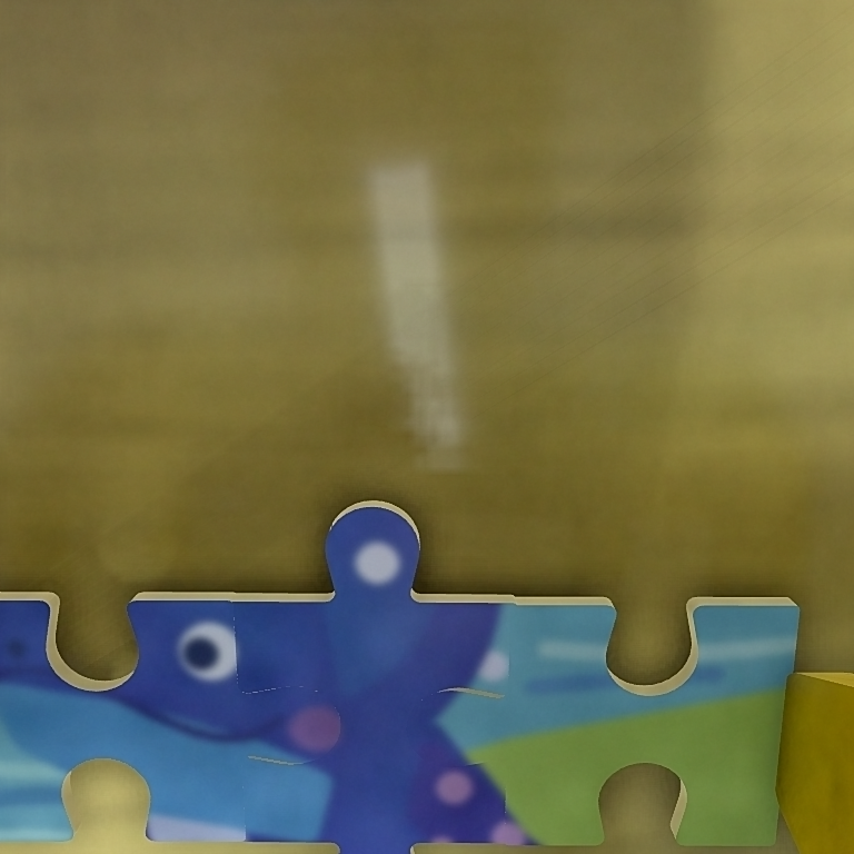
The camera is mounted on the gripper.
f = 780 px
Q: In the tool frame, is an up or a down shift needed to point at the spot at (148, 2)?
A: Up.
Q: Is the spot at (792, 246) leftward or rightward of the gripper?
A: Right.
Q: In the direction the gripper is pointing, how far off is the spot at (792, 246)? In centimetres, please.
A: 1.2 cm.
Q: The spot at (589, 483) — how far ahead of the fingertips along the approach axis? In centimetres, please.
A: 1.3 cm.
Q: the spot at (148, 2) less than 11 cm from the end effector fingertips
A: Yep.
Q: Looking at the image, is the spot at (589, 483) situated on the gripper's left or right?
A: Right.
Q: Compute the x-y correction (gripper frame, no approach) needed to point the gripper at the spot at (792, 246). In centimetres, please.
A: Right: 4.5 cm; up: 5.0 cm.
